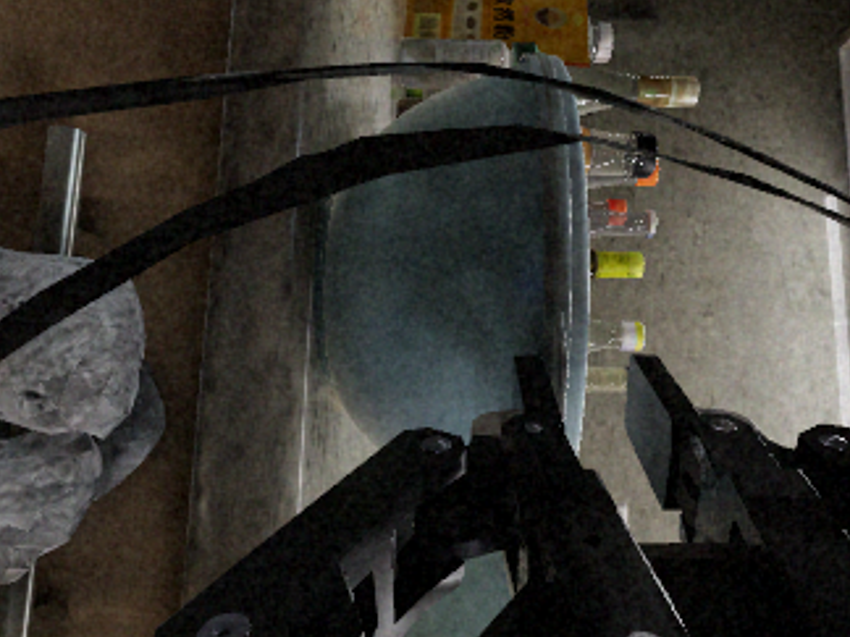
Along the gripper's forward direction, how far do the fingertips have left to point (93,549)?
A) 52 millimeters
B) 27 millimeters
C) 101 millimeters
A)
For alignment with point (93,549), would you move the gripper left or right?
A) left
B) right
A)
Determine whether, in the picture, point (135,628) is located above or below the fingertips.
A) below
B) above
A)
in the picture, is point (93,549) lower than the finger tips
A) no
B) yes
B)
